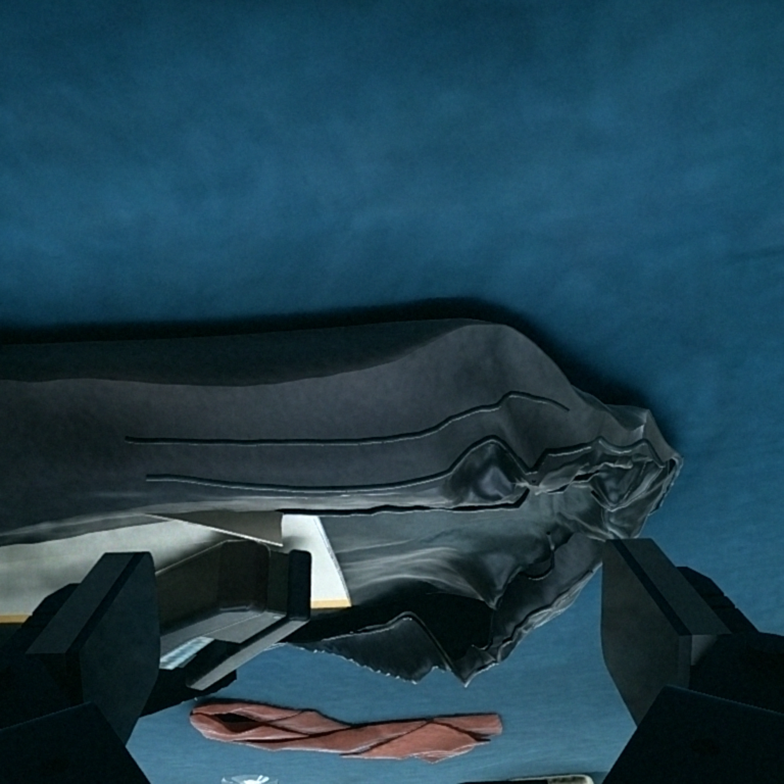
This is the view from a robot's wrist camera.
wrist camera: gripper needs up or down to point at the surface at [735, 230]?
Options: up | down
up
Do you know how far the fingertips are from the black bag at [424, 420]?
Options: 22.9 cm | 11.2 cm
11.2 cm
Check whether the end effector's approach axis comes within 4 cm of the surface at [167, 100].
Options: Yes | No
No
